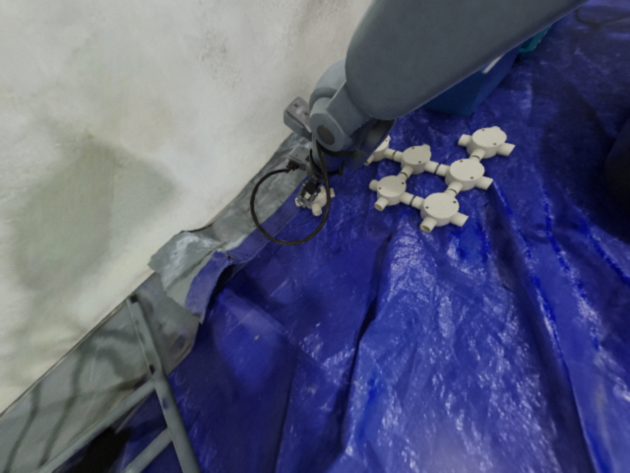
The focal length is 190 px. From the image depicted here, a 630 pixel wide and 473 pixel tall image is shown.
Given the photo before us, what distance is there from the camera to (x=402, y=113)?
0.16 metres

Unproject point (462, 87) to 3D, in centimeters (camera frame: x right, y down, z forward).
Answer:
(38.7, -39.2, 50.8)

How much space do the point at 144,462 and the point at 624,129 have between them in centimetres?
108.7

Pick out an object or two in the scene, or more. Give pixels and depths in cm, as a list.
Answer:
- white fitting (432, 215): 40.7 cm

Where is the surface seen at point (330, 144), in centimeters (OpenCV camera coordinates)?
(1.9, -11.6, 24.3)

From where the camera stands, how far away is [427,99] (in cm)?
13.6

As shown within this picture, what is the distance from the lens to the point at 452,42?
4.08 inches

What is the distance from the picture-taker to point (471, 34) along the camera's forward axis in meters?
0.10

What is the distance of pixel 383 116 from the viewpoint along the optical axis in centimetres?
16.7

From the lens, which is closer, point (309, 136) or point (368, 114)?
point (368, 114)

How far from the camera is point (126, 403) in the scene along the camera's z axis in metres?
0.41

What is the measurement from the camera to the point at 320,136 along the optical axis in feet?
0.79

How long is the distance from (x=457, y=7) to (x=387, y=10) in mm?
37

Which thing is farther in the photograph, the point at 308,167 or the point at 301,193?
the point at 301,193

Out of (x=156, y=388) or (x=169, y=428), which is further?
(x=156, y=388)

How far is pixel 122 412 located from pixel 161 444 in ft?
0.43

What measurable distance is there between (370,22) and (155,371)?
25.99 inches

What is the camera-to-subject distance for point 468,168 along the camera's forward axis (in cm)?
43.6
